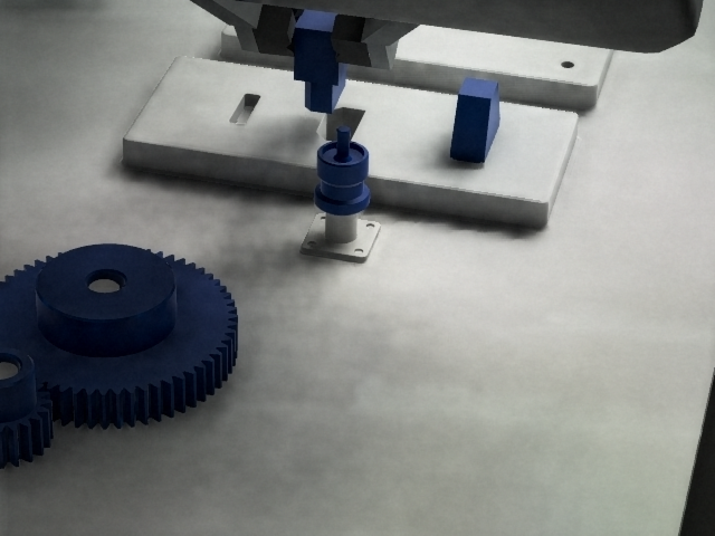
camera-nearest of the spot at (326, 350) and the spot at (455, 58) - the spot at (326, 350)
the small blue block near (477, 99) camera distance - 64.4 cm
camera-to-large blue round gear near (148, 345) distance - 57.1 cm
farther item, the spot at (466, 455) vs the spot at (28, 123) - the spot at (28, 123)
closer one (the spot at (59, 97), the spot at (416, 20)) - the spot at (416, 20)
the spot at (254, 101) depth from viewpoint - 67.8 cm
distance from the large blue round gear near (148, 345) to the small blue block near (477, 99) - 12.6 cm
